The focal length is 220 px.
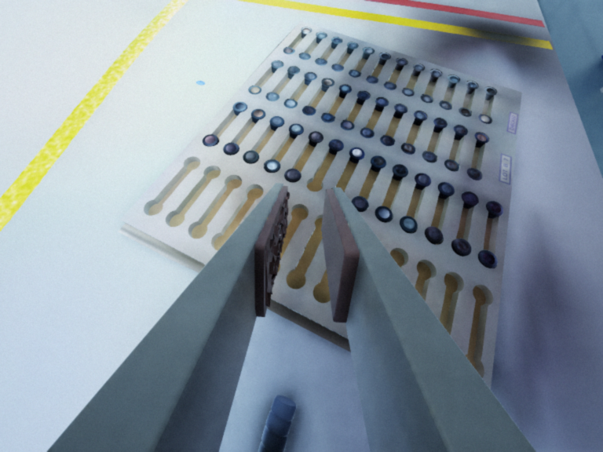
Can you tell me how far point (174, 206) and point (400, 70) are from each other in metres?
0.22

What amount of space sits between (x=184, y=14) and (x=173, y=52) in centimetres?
6.3

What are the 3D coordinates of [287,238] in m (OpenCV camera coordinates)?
(-0.008, 0.008, 0.131)

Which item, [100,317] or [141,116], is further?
[141,116]

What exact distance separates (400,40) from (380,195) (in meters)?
0.19

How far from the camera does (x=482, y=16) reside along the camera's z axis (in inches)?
9.67

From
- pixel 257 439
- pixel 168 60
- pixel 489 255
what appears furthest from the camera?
pixel 168 60

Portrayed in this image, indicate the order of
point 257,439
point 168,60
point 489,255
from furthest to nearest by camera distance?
point 168,60 → point 489,255 → point 257,439

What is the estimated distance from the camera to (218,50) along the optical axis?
7.90 inches

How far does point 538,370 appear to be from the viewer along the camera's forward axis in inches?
4.38

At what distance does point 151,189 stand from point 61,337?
0.281 feet

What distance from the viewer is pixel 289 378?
10.5 cm

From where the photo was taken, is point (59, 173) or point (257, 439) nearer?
point (257, 439)

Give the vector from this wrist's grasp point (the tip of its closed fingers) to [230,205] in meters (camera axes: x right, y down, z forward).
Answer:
(-0.045, -0.004, 0.035)

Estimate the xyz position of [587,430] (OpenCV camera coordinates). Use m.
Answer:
(0.134, 0.096, 0.102)

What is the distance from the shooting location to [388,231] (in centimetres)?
13.1

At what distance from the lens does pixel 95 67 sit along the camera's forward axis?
0.606 feet

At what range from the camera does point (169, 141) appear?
15.7cm

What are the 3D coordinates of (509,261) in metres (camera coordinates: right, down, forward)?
(0.126, 0.022, 0.133)

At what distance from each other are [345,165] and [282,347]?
11.7cm

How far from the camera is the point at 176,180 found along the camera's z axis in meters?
0.14

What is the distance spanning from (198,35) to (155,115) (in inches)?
4.19

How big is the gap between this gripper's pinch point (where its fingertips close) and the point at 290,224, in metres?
0.04

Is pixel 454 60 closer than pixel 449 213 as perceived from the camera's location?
No

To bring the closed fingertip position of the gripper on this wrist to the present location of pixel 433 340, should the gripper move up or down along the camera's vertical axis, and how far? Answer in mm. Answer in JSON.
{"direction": "down", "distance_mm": 21}

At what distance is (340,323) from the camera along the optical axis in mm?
110

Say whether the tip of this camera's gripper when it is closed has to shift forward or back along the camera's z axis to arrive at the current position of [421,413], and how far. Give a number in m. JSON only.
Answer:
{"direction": "back", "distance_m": 0.077}
